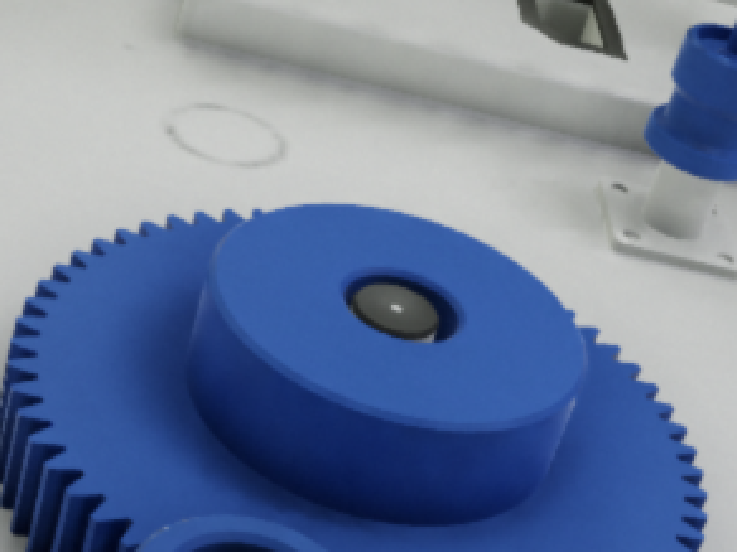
### Identify whichever of the blue stepped cylinder seen at (x=718, y=102) and the spot at pixel (x=235, y=389) lies farther from the camera.
It's the blue stepped cylinder seen at (x=718, y=102).

### Report the depth value at the spot at pixel (x=261, y=354).
Maybe 131 mm.

### In this picture, how far from the camera is the spot at pixel (x=389, y=157)?
Approximately 210 mm.

